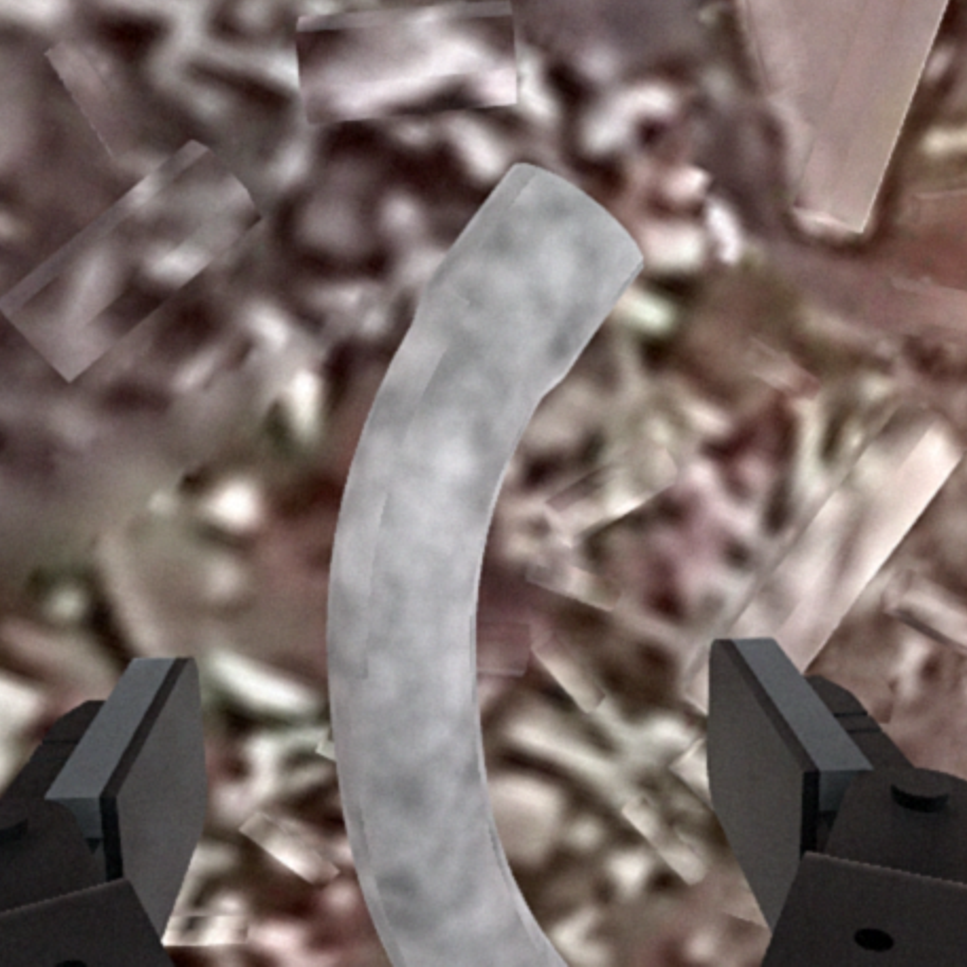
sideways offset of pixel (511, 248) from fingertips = right: 7 mm
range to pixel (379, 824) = 160 mm
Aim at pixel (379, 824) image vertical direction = down
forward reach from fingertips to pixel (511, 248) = 19 mm
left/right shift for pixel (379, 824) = left: 10 mm
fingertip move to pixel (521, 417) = right: 9 mm; up: 34 mm; forward: 19 mm
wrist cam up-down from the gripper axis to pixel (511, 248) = up: 56 mm
